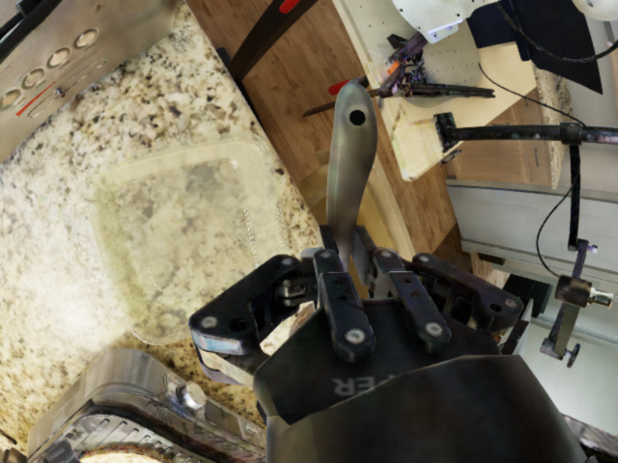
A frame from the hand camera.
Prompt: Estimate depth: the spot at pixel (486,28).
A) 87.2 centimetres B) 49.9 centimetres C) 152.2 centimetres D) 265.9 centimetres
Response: B

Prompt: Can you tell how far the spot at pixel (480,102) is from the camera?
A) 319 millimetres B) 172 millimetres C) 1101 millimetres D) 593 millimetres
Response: D

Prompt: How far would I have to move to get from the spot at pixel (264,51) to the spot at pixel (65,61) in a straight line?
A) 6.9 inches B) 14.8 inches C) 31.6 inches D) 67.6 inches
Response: C

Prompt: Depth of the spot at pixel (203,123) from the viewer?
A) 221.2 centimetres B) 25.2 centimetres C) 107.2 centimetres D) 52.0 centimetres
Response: B

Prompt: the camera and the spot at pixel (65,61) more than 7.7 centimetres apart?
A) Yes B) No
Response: A

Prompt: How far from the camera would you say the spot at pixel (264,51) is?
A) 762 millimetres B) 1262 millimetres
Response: A

